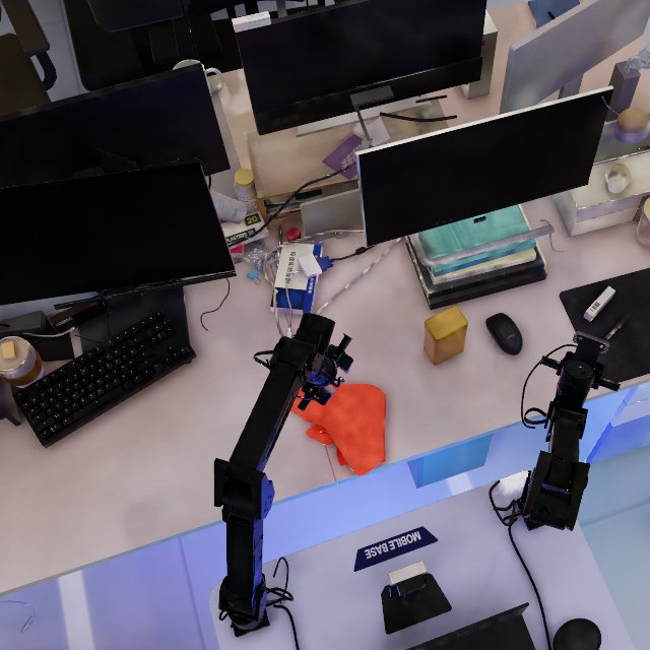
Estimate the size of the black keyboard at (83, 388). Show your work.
True size ~ 35.8 cm
Endpoints: (28, 422), (180, 330)
Size in pixels = sqrt((180 - 28)**2 + (422 - 330)**2) = 178 px
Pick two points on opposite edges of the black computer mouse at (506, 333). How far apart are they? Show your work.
True size ~ 10.8 cm
Endpoints: (493, 314), (519, 353)
Size in pixels = sqrt((519 - 493)**2 + (353 - 314)**2) = 47 px
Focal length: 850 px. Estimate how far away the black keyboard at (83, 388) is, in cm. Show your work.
Depth = focal length * true size / size in pixels = 850 * 35.8 / 178 = 171.0 cm
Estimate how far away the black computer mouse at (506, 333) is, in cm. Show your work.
Depth = focal length * true size / size in pixels = 850 * 10.8 / 47 = 195.3 cm
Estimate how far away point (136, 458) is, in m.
1.78
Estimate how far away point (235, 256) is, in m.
2.00
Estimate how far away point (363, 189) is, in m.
1.66
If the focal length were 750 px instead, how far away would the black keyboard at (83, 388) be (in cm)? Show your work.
Depth = focal length * true size / size in pixels = 750 * 35.8 / 178 = 150.8 cm
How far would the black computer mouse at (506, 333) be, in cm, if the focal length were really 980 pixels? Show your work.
Depth = focal length * true size / size in pixels = 980 * 10.8 / 47 = 225.2 cm
